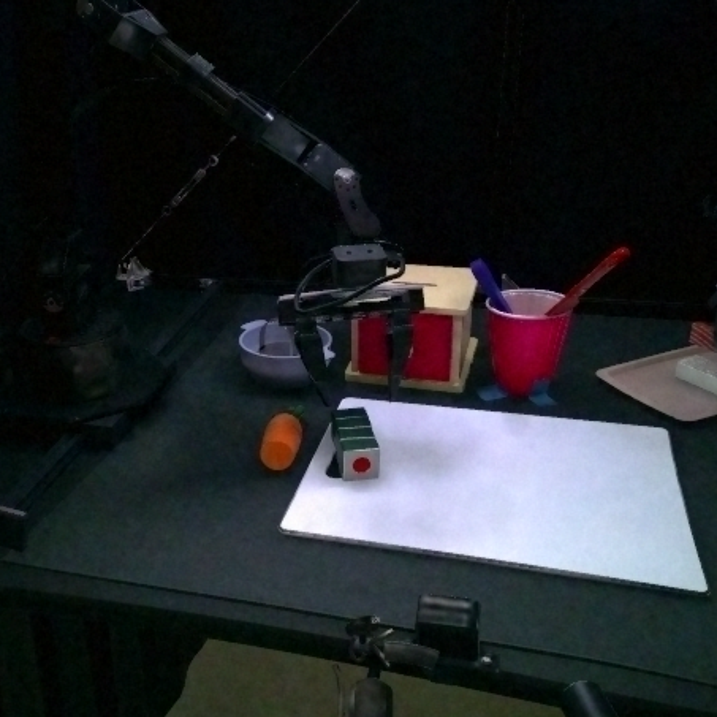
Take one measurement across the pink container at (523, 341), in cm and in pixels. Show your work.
True span ≈ 13.2 cm
Edges: (516, 395), (531, 289)
Apparent span = √((531 − 516)² + (395 − 289)²) = 107 px
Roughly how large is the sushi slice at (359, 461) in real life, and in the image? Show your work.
True span ≈ 4.1 cm
Edges: (359, 438), (359, 479)
Apparent span = 479 − 438 = 41 px
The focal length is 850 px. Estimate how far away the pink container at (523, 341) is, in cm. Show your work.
Distance from the camera = focal length × true span / apparent span = 850 × 13.2 / 107 = 104.9 cm
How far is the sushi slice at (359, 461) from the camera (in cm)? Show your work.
Distance from the camera = focal length × true span / apparent span = 850 × 4.1 / 41 = 85.0 cm
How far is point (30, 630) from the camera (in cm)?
103.0
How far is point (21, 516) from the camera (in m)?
0.47
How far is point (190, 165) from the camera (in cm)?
133.4
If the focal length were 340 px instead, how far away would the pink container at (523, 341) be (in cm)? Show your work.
Distance from the camera = focal length × true span / apparent span = 340 × 13.2 / 107 = 41.9 cm
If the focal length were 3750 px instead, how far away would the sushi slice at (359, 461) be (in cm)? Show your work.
Distance from the camera = focal length × true span / apparent span = 3750 × 4.1 / 41 = 375.0 cm
